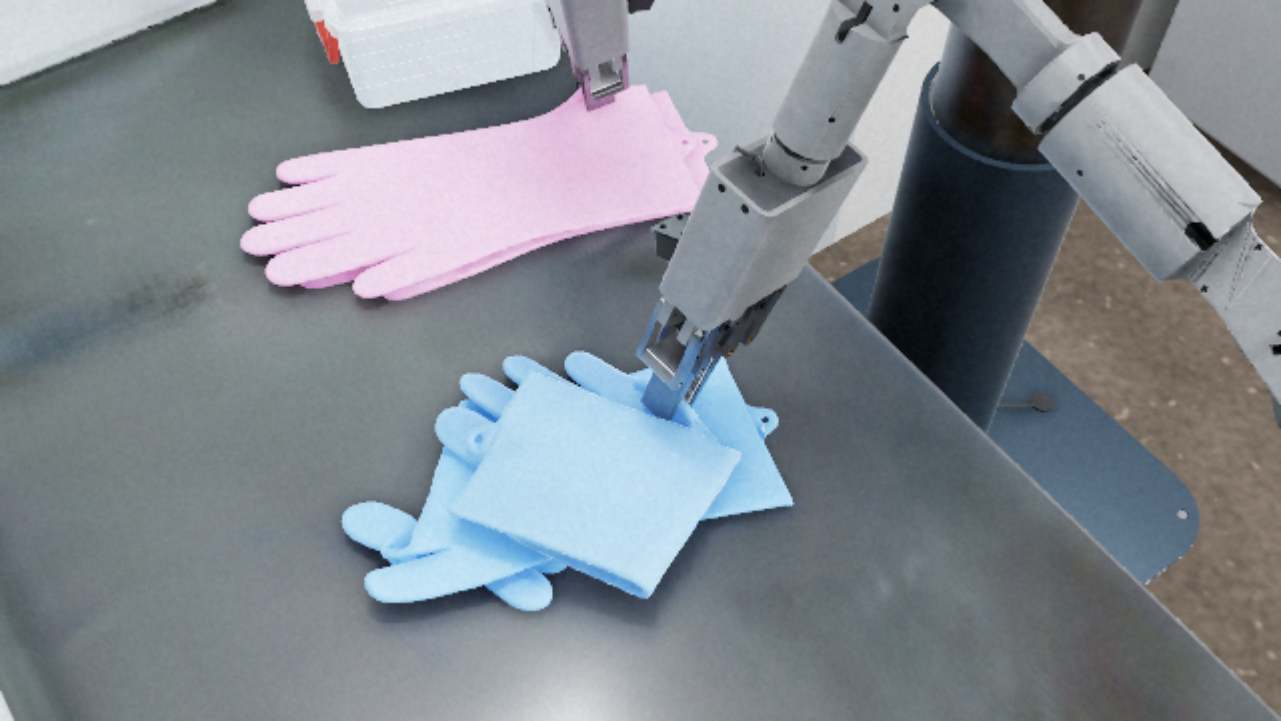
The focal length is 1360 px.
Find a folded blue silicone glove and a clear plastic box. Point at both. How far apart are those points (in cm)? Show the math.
Folded blue silicone glove: pixel (555, 479), depth ≈ 82.2 cm
Clear plastic box: pixel (467, 47), depth ≈ 105.1 cm
Difference across the image ≈ 32.5 cm
Depth difference = 105.1 − 82.2 = 22.9 cm
Total distance = √(difference across the image² + depth difference²) = √(32.5² + 22.9²) = 39.8 cm
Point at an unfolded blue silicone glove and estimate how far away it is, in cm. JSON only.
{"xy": [437, 533], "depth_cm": 81.2}
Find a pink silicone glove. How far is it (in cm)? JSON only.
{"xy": [475, 269], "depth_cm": 96.5}
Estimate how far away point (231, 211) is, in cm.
100.2
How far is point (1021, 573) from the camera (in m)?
0.833
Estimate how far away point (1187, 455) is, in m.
1.900
